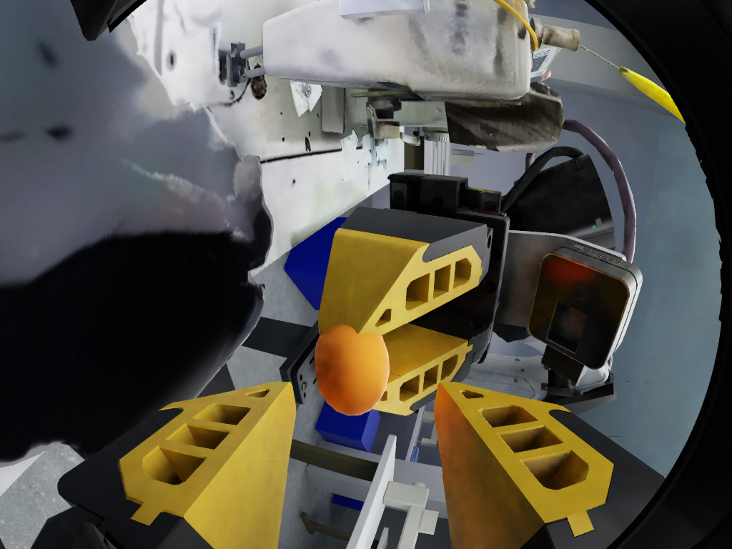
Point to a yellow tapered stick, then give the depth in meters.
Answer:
[651,90], 0.132 meters

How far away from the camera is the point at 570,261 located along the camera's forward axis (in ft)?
0.356

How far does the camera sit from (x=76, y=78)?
3.78 inches

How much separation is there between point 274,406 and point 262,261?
0.741ft

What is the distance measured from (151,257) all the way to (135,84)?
0.352 ft

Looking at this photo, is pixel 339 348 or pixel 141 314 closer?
pixel 339 348

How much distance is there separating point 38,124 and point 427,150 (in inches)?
67.68

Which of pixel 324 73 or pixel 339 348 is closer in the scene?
pixel 339 348

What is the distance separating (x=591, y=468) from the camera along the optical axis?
3.9 centimetres

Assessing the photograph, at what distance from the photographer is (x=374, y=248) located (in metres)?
0.104

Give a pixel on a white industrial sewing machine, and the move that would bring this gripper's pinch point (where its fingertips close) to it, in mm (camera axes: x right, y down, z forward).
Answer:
(392,78), offset (17, -157, 81)

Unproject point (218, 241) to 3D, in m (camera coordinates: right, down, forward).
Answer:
(-0.116, -0.026, 0.237)

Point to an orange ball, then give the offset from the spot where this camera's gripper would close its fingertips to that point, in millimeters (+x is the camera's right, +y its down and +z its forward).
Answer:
(358, 376), offset (-1, -8, -4)

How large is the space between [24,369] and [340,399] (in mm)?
157

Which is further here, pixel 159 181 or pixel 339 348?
pixel 159 181

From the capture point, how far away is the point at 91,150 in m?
0.118

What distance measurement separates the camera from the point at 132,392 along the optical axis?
0.158 metres

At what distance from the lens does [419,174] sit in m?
0.160

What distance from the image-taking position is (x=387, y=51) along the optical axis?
0.541 feet

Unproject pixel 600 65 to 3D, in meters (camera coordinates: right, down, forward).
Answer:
(1.185, -1.059, 1.100)
